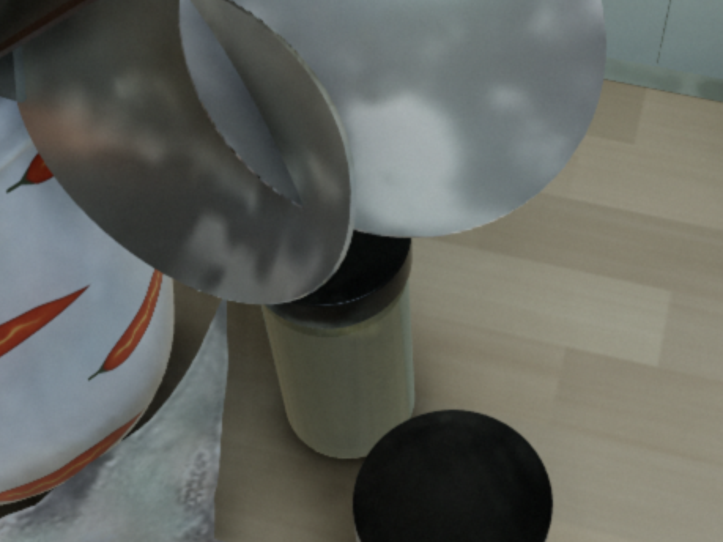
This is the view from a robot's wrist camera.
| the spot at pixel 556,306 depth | 18.3 inches. |
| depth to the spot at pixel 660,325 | 18.0 inches. |
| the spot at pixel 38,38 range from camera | 11.3 inches. |
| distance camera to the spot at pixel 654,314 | 18.1 inches. |
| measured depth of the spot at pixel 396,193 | 9.8 inches. |
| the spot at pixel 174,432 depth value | 15.8 inches. |
